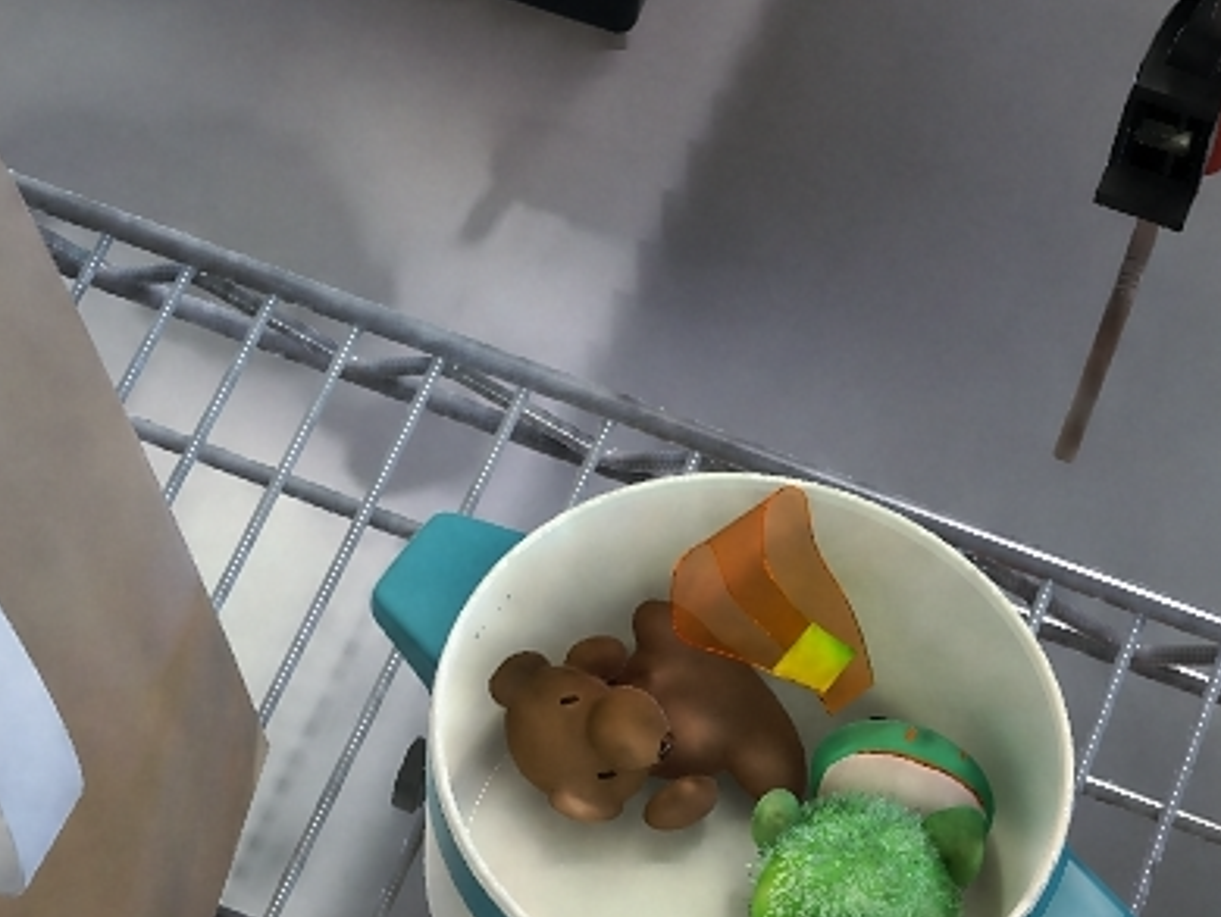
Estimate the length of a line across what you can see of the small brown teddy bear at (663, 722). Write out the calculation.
Actual size ≈ 7.2 cm
Opposite edges: (547, 794), (851, 606)
Size in the image = √((851 - 547)² + (794 - 606)²) = 357 px
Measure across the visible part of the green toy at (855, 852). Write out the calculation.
Actual size ≈ 4.5 cm
Opposite edges: (757, 845), (982, 863)
Size in the image = √((982 - 757)² + (863 - 845)²) = 226 px
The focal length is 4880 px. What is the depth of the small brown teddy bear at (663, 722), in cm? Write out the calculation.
Depth = focal length · actual size / size in the image = 4880 · 7.2 / 357 = 98.4 cm
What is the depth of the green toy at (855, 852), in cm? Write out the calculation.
Depth = focal length · actual size / size in the image = 4880 · 4.5 / 226 = 97.2 cm
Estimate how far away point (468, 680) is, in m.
0.975
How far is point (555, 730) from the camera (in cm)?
98.3
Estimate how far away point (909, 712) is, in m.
1.011
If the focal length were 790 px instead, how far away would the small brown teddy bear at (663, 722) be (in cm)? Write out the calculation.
Depth = focal length · actual size / size in the image = 790 · 7.2 / 357 = 15.9 cm
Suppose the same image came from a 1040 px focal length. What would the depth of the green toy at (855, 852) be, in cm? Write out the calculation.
Depth = focal length · actual size / size in the image = 1040 · 4.5 / 226 = 20.7 cm
